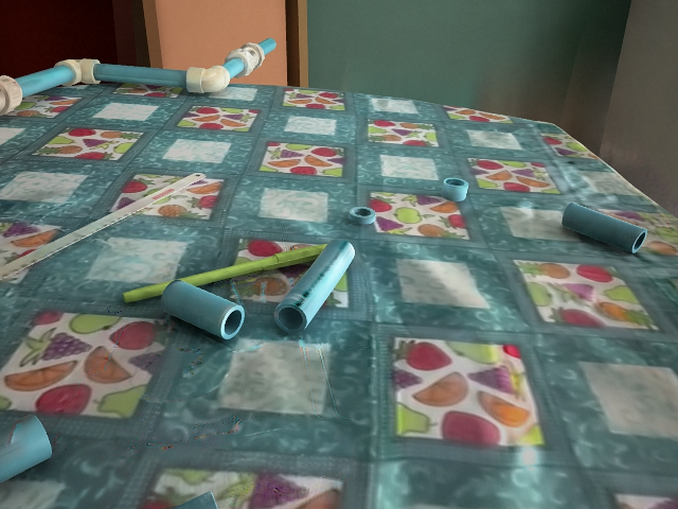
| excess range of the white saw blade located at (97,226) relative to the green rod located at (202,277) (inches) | 2.5 |
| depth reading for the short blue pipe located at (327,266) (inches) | 16.4 |
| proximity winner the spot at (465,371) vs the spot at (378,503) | spot at (378,503) |
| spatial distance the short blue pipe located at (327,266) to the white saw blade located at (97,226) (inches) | 7.3 |
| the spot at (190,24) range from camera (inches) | 55.8 |
